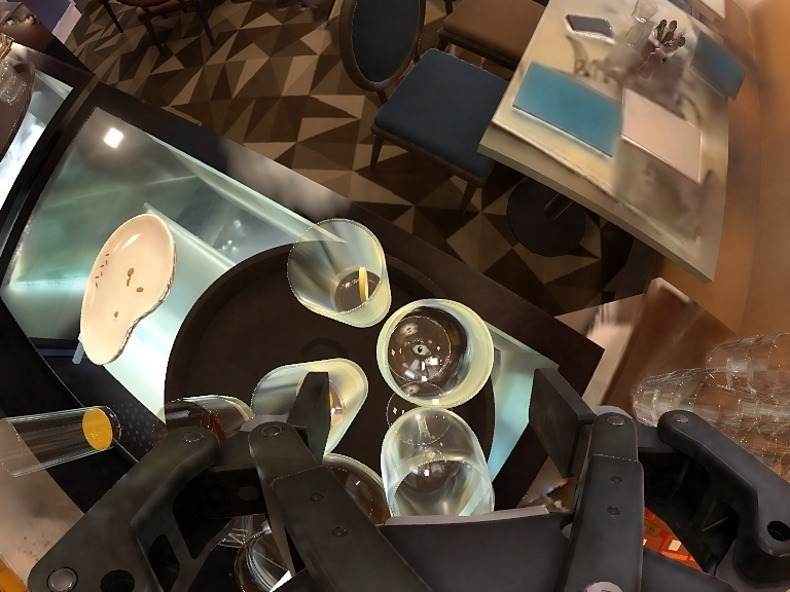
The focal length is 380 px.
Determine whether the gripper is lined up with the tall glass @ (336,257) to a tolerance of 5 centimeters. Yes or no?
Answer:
No.
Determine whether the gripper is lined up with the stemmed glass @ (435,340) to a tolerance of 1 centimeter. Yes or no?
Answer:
No.
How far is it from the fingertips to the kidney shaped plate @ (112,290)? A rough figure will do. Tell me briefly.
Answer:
I'd put it at 44 centimeters.
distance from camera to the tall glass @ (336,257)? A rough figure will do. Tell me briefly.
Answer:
The depth is 31 centimeters.
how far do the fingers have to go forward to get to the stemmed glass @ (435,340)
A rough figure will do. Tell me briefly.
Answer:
It's 13 centimeters.
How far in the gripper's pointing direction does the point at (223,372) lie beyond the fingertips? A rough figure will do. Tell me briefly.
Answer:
I'd say 23 centimeters.
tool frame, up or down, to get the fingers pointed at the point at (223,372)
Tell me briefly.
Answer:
It's down.
